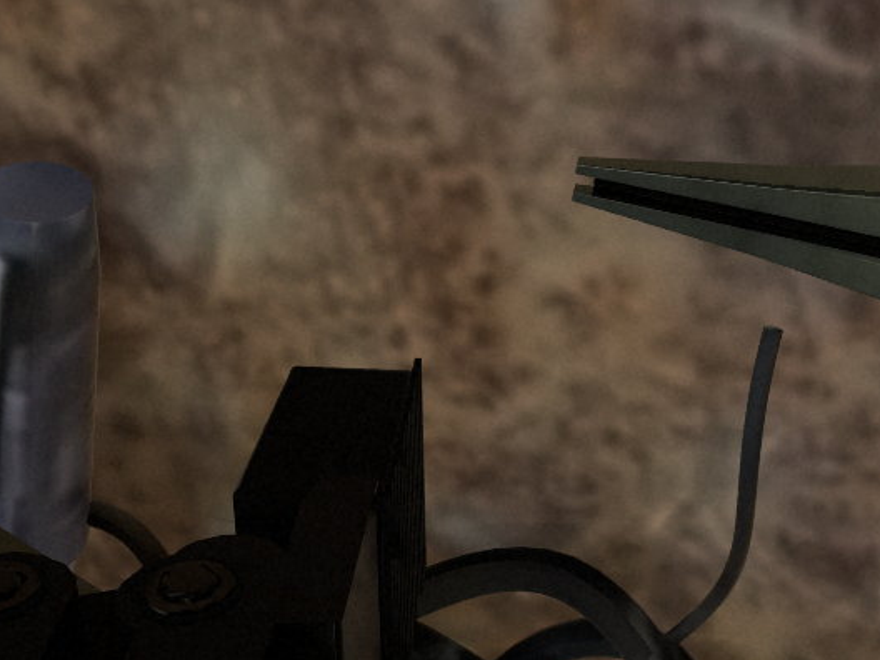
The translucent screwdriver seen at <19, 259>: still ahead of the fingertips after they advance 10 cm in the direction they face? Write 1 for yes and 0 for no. 0
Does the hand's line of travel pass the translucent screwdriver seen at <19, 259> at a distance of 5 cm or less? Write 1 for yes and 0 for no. 0
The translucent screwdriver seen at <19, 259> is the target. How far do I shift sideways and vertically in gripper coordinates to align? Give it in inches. You'd move 3.0 in to the left and 0.5 in down.
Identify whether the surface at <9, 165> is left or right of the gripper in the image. Easy: left.
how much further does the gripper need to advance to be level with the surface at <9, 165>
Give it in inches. About 2.9 in along the axis.
